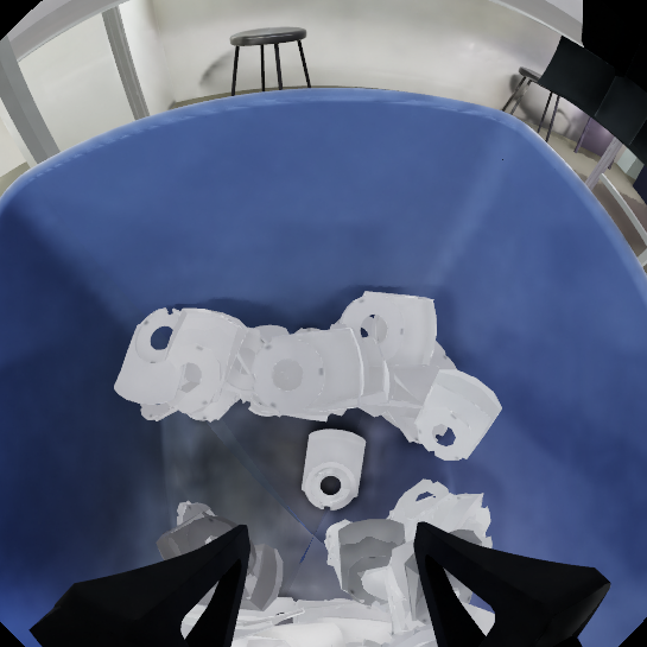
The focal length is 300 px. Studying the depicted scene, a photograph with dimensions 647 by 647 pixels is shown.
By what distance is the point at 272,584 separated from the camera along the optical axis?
15.4 centimetres

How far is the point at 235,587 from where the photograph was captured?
71 mm

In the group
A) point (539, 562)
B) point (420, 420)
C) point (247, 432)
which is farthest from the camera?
point (247, 432)

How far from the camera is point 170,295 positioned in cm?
25.9

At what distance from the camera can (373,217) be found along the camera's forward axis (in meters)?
0.222

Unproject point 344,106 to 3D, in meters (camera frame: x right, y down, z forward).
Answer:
(0.012, -0.124, 0.139)

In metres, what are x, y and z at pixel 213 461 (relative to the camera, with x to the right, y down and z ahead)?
(-0.121, 0.150, 0.286)

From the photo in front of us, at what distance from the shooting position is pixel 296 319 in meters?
0.340

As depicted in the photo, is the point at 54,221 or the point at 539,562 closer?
the point at 539,562

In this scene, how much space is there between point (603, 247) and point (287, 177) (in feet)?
0.639

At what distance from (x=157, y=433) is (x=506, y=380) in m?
0.355

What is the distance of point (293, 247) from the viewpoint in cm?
23.8

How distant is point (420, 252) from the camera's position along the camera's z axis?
0.267 metres

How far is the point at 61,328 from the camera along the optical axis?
0.549ft

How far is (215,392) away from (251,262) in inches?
4.39

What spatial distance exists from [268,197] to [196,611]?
0.323 m

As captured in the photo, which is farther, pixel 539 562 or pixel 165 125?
pixel 165 125
